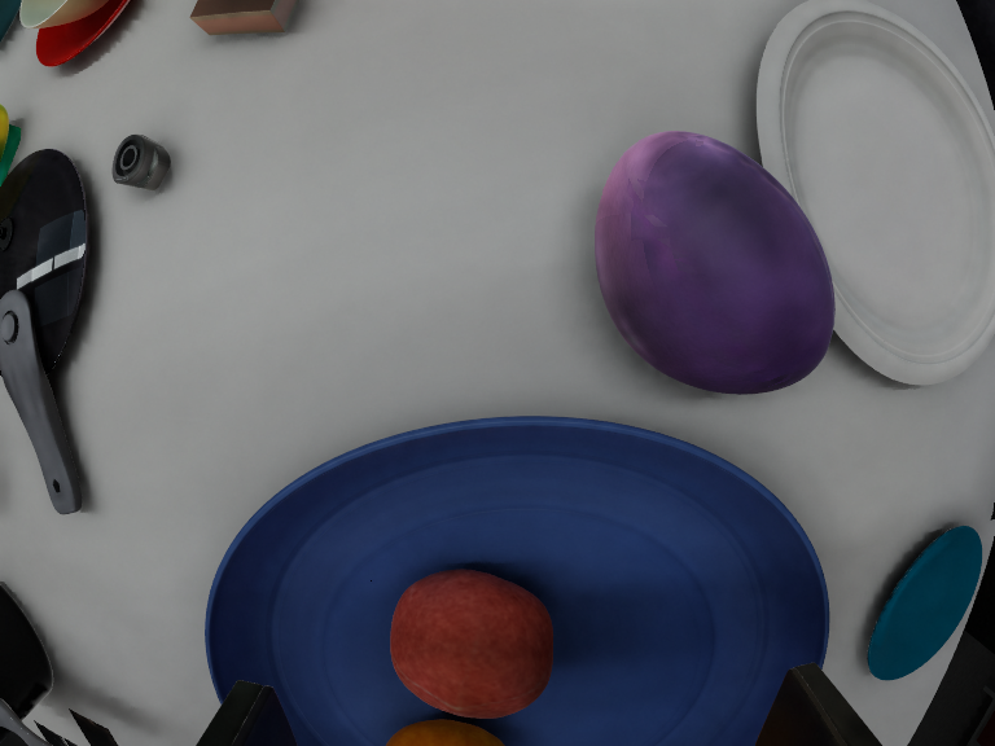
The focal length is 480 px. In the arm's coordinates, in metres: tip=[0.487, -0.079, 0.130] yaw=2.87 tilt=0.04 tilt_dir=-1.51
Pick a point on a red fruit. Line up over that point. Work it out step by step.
Red fruit: pixel (468, 670)
Going straight down, the gripper lands at: (517, 518)
Error right in the picture ≈ -0.014 m
Error up in the picture ≈ -0.030 m
Picture right, in the arm's axes = (cos(yaw), sin(yaw)) = (cos(2.87), sin(2.87)) = (-0.963, 0.268)
Picture up, in the arm's axes = (-sin(yaw), cos(yaw)) = (-0.268, -0.963)
Move = error right · picture right + error up · picture up = -0.014 · (-0.963, 0.268) + (-0.030) · (-0.268, -0.963) = (0.022, 0.025) m
Target = tip + move = (0.487, -0.079) + (0.022, 0.025) = (0.509, -0.054) m
Distance to move = √(0.022² + 0.025²) = 0.033 m
Lined up before moving (within 0.02 m)? 0.033 ≥ 0.02, so no
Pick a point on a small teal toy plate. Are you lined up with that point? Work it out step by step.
Small teal toy plate: pixel (934, 609)
Going straight down, the gripper lands at: (517, 518)
Error right in the picture ≈ 0.251 m
Error up in the picture ≈ -0.088 m
Picture right, in the arm's axes = (cos(yaw), sin(yaw)) = (cos(2.87), sin(2.87)) = (-0.963, 0.268)
Picture up, in the arm's axes = (-sin(yaw), cos(yaw)) = (-0.268, -0.963)
Move = error right · picture right + error up · picture up = 0.251 · (-0.963, 0.268) + (-0.088) · (-0.268, -0.963) = (-0.218, 0.152) m
Target = tip + move = (0.487, -0.079) + (-0.218, 0.152) = (0.269, 0.073) m
Distance to move = √((-0.218)² + 0.152²) = 0.266 m
Lined up (within 0.02 m)? 0.266 ≥ 0.02, so no
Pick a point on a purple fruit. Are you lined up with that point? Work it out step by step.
Purple fruit: pixel (666, 228)
Going straight down, the gripper lands at: (517, 518)
Error right in the picture ≈ 0.033 m
Error up in the picture ≈ 0.091 m
Picture right, in the arm's axes = (cos(yaw), sin(yaw)) = (cos(2.87), sin(2.87)) = (-0.963, 0.268)
Picture up, in the arm's axes = (-sin(yaw), cos(yaw)) = (-0.268, -0.963)
Move = error right · picture right + error up · picture up = 0.033 · (-0.963, 0.268) + 0.091 · (-0.268, -0.963) = (-0.056, -0.079) m
Target = tip + move = (0.487, -0.079) + (-0.056, -0.079) = (0.431, -0.158) m
Distance to move = √((-0.056)² + (-0.079)²) = 0.097 m
Lined up (within 0.02 m)? 0.097 ≥ 0.02, so no
